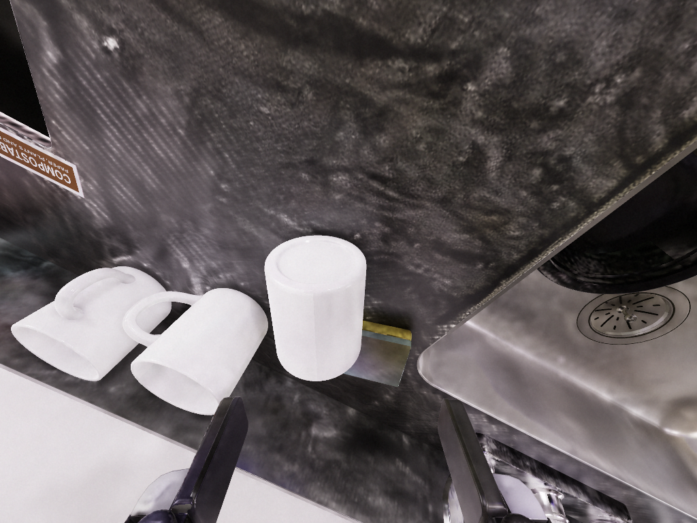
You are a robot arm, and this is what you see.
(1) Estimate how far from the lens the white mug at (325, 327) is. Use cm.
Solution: About 15.5cm
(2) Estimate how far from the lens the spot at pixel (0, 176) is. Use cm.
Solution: About 24.0cm
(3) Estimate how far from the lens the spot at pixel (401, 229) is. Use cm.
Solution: About 17.7cm
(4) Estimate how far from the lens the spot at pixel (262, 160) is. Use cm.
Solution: About 17.2cm
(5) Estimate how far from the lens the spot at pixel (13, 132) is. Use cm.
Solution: About 20.7cm
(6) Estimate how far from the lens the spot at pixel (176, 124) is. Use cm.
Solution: About 17.1cm
